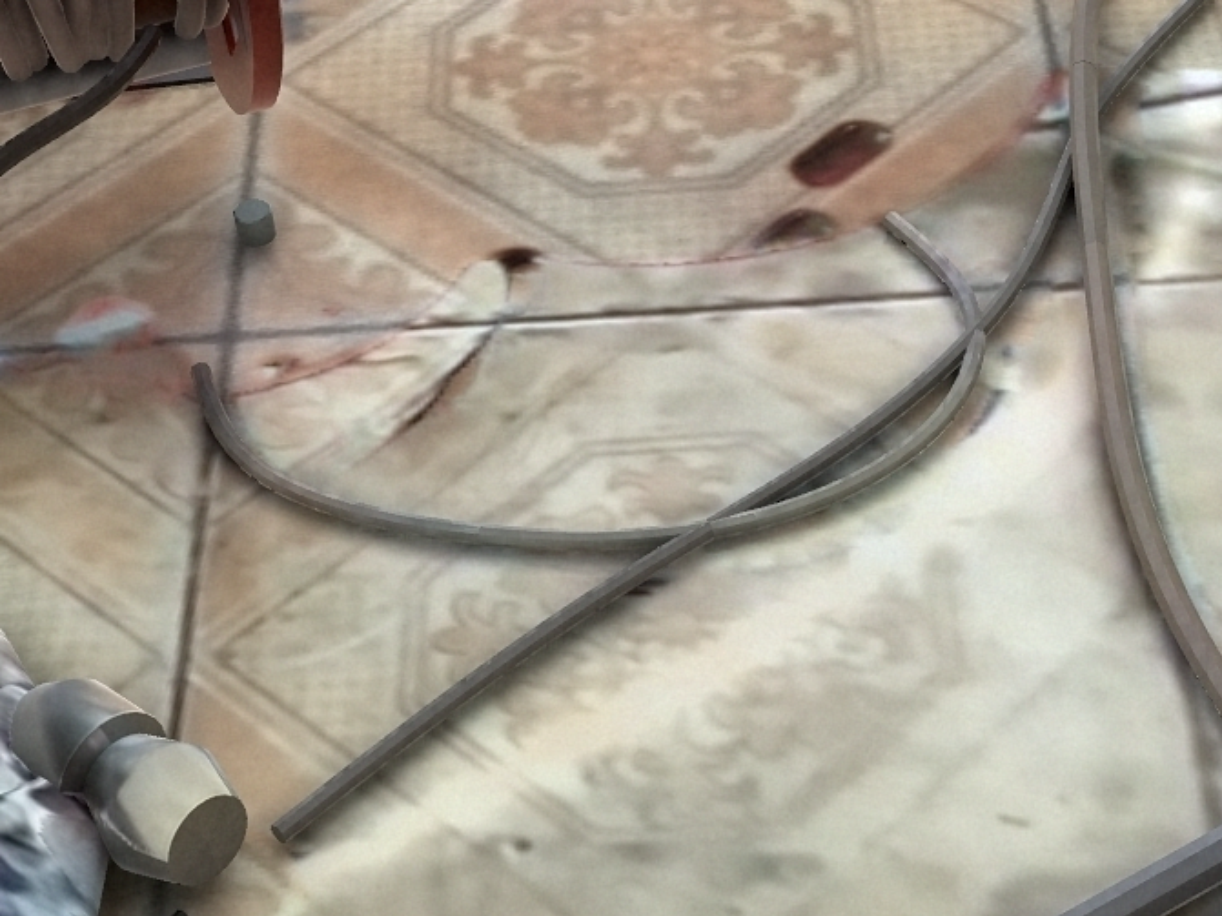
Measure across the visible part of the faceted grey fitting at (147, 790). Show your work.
Real span ≈ 7.7 cm
Edge pixels: (47, 683), (222, 871)
Apparent span = √((222 − 47)² + (871 − 683)²) = 257 px
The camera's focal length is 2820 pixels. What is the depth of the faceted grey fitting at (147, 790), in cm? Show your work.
Distance = focal length × real span ÷ apparent span = 2820 × 7.7 ÷ 257 = 84.5 cm
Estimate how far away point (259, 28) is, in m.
0.897
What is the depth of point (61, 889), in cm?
77.6
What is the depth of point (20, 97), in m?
0.934
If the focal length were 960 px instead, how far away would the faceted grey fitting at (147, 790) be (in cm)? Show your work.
Distance = focal length × real span ÷ apparent span = 960 × 7.7 ÷ 257 = 28.8 cm
